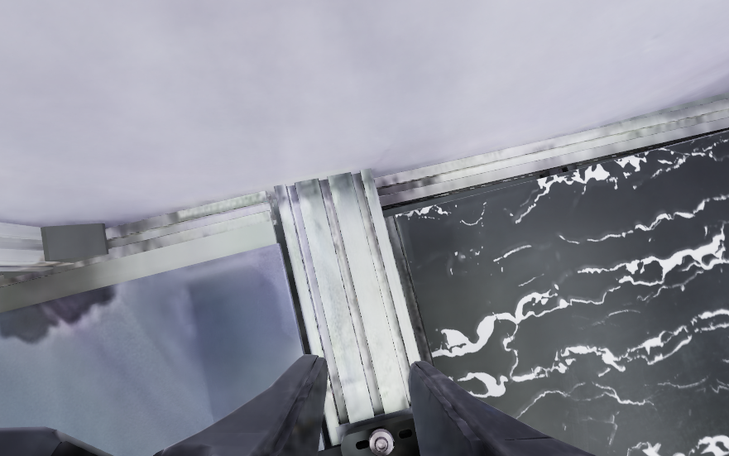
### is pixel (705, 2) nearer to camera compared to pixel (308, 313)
yes

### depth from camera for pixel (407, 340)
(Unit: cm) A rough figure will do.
approximately 33 cm

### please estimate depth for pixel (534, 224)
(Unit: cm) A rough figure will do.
approximately 34 cm

